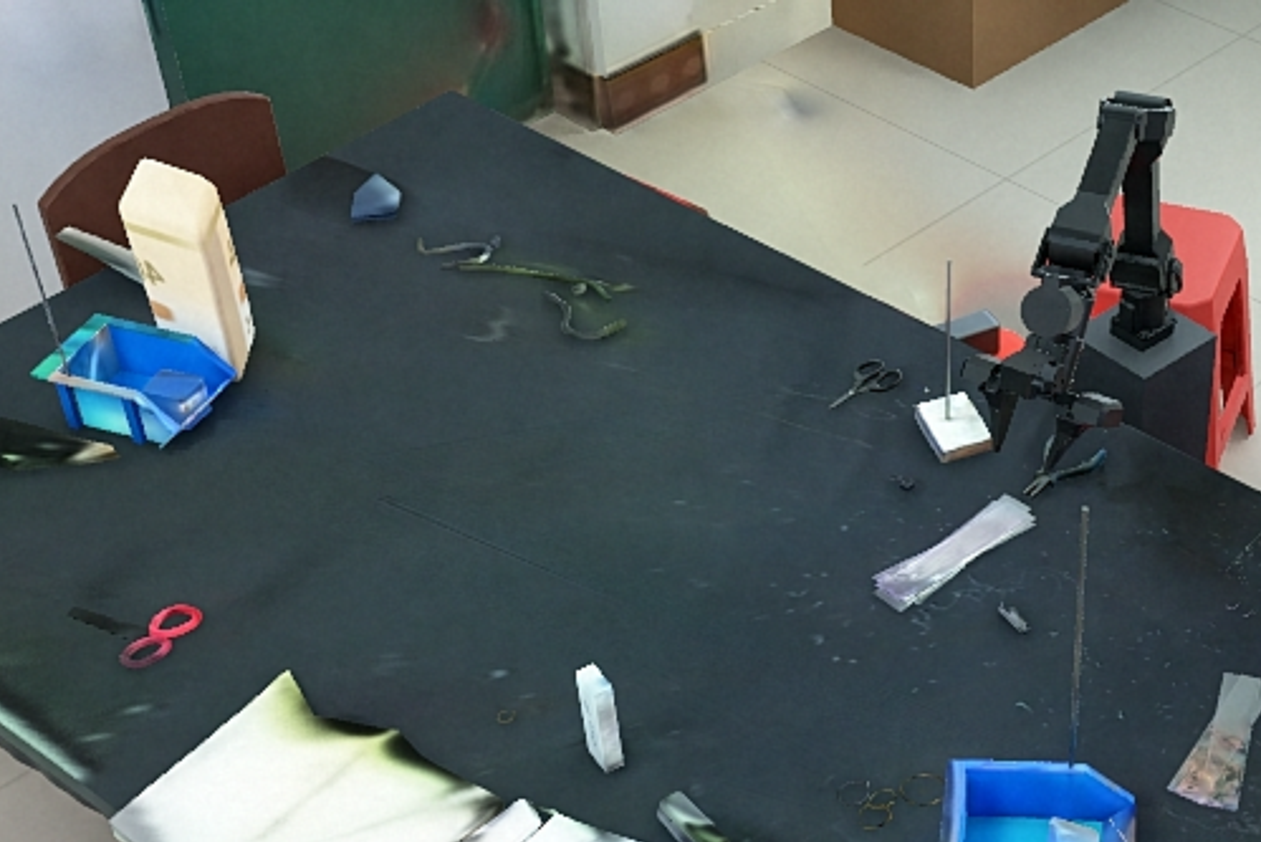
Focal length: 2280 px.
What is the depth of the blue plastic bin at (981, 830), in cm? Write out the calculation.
Real size ≈ 20.7 cm
Edges: (940, 830), (1134, 841)
Apparent size = sqrt((1134 - 940)^2 + (841 - 830)^2) = 194 px
Distance = focal length * real size / apparent size = 2280 * 20.7 / 194 = 243.3 cm
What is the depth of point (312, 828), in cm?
238.0
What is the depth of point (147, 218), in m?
2.841
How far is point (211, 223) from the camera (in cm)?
286.2
